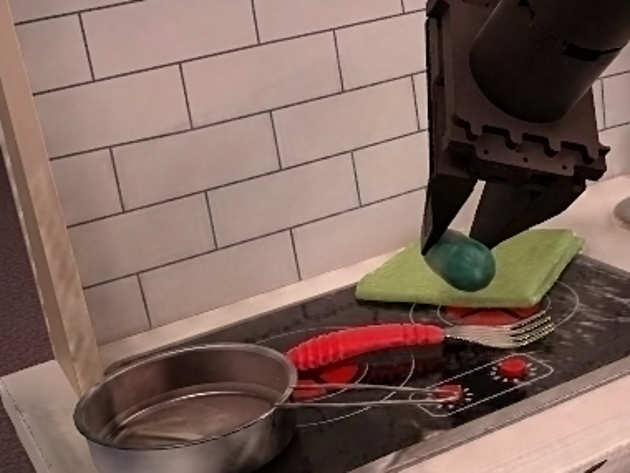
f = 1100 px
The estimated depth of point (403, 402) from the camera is forty-four centimetres.
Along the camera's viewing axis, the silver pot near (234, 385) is fifty-four centimetres out.
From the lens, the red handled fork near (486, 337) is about fifty-five centimetres away.
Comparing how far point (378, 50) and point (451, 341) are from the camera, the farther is point (378, 50).
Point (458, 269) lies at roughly fifty-three centimetres from the camera.
